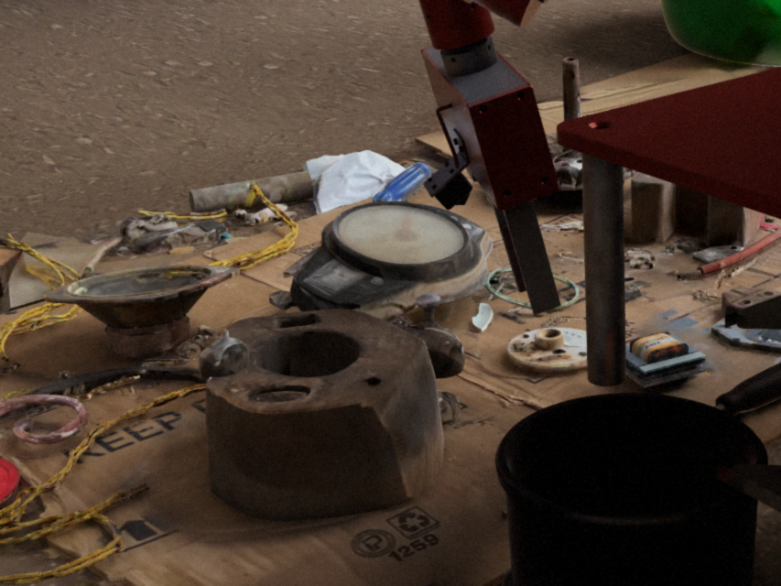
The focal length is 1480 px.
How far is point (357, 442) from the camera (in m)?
0.88
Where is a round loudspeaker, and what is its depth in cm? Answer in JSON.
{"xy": [128, 312], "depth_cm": 109.9}
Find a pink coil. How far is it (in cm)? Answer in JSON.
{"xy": [42, 399], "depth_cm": 103.3}
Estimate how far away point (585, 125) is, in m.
0.71
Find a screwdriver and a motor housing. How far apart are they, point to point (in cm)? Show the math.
Screwdriver: pixel (743, 396), depth ≈ 98.4 cm
Motor housing: pixel (351, 397), depth ≈ 87.8 cm
Difference in the image plane ≈ 25.3 cm
Depth difference = 98.4 - 87.8 = 10.6 cm
Distance = sqrt(difference in the image plane^2 + depth difference^2) = sqrt(25.3^2 + 10.6^2) = 27.4 cm
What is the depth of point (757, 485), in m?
0.66
